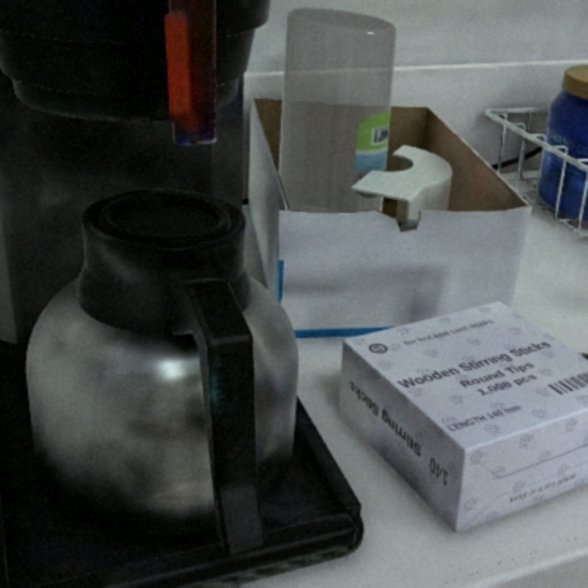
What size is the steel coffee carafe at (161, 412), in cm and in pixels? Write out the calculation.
Actual size: about 16.1 cm
Endpoints: (160, 537), (163, 258)
Apparent size = sqrt((163 - 160)^2 + (537 - 258)^2) = 279 px
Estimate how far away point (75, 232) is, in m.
0.581
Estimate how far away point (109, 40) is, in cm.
36.7
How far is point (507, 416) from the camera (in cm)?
52.1
